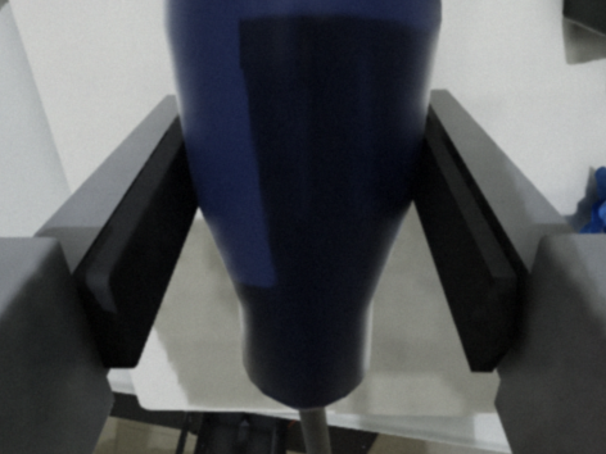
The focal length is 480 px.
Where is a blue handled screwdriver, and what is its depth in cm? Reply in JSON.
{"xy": [290, 51], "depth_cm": 4.5}
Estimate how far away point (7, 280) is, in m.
0.035
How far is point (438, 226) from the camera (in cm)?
5.8
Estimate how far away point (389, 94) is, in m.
0.050
